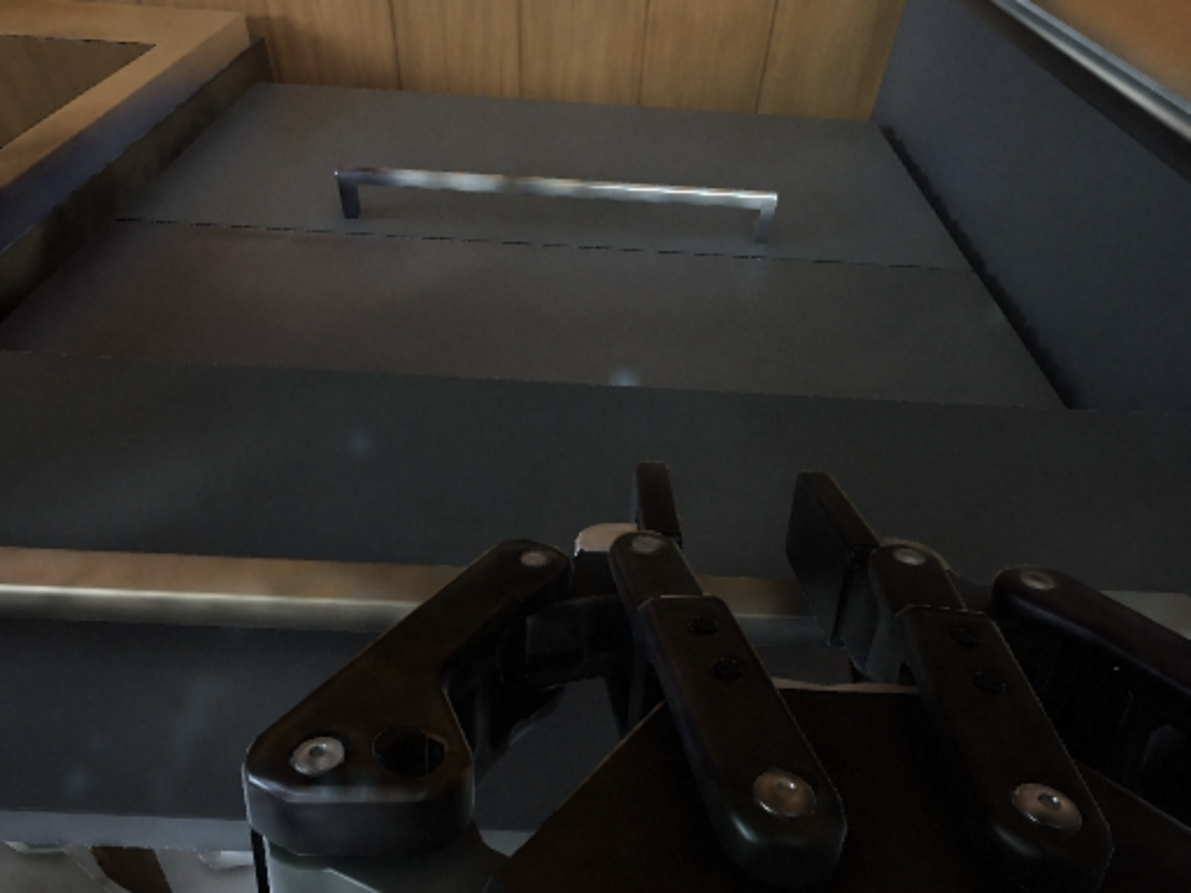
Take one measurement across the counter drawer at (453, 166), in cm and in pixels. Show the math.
Actual size ≈ 65.6 cm
Edge pixels: (186, 150), (923, 195)
Size in the image = sqrt((923 - 186)^2 + (195 - 150)^2) = 738 px
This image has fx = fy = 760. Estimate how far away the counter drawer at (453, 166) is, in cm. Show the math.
Distance = focal length * actual size / size in the image = 760 * 65.6 / 738 = 67.6 cm
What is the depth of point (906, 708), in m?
0.096
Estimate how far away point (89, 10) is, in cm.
77.1
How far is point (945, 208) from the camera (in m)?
0.683
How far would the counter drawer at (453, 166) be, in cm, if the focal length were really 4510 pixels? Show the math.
Distance = focal length * actual size / size in the image = 4510 * 65.6 / 738 = 400.9 cm
